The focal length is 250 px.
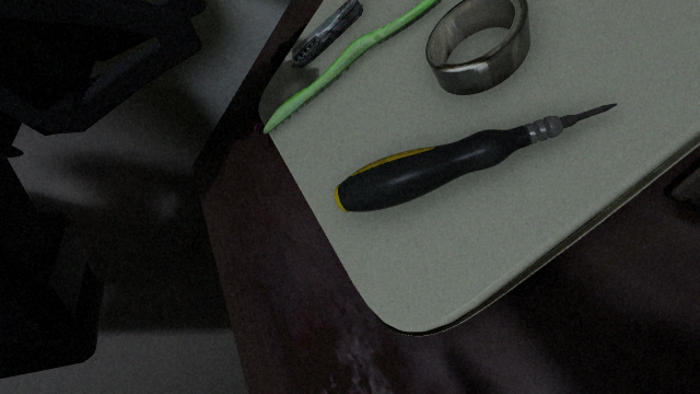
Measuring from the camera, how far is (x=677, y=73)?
0.08 meters

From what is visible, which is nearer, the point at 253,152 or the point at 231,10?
the point at 253,152

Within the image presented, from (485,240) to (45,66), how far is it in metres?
0.19

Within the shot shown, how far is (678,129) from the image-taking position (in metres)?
0.07

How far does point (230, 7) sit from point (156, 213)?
396mm

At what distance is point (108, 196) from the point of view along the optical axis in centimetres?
42.4

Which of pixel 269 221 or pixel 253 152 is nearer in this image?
pixel 269 221

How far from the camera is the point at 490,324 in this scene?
0.388ft

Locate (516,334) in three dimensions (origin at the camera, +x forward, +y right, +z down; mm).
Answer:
(111, 75, 62)

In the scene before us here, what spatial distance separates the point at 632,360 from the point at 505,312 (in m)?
0.04

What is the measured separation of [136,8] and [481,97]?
0.476 feet

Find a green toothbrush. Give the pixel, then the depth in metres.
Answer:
(281, 116), 0.204 metres

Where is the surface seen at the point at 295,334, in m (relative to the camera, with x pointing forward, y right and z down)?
(0.187, -0.041, 0.104)

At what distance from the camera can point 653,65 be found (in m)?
0.08

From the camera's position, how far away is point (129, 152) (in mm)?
413

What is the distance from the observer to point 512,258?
0.09 metres

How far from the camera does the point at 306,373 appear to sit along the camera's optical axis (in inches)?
6.77
